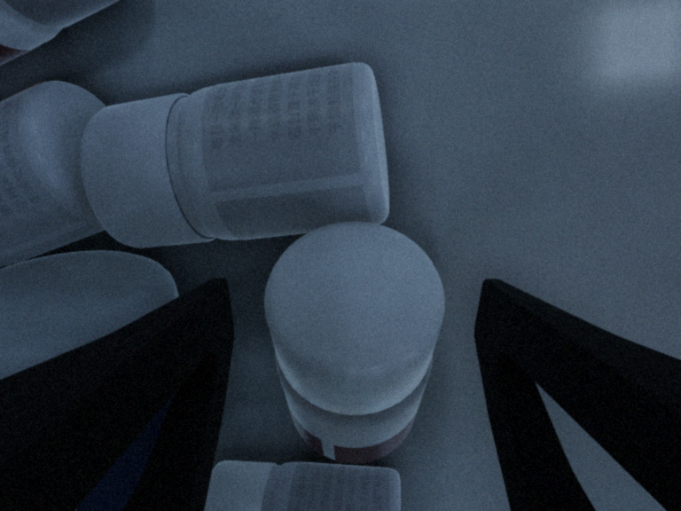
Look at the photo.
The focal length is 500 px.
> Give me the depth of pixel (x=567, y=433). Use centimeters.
13.9 centimetres
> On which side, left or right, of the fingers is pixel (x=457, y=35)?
right
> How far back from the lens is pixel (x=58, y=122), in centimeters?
9.3 centimetres
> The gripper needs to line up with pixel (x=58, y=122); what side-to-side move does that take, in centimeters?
left by 5.6 centimetres
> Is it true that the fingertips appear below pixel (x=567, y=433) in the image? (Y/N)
N
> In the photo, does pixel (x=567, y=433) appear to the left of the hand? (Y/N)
N
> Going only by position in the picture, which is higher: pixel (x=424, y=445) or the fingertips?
the fingertips
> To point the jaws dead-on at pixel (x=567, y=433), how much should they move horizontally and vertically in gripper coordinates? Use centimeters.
right by 6.0 centimetres / down by 5.4 centimetres
